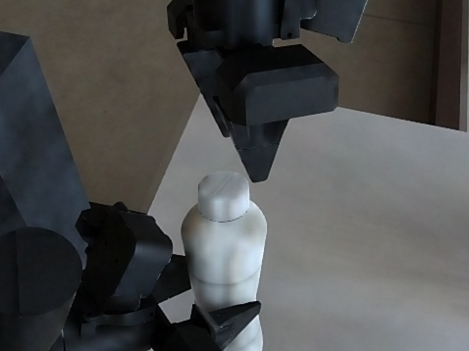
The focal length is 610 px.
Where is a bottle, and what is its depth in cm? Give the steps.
Location: (216, 270)
Endpoints: (185, 258), (262, 254)
Span in pixels = √((262 - 185)² + (258 - 254)²) = 77 px
True span ≈ 5.9 cm
Distance from the camera = focal length · true span / span in pixels = 610 · 5.9 / 77 = 46.7 cm
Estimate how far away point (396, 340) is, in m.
0.591
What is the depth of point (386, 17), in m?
2.066
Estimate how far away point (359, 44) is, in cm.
196.9
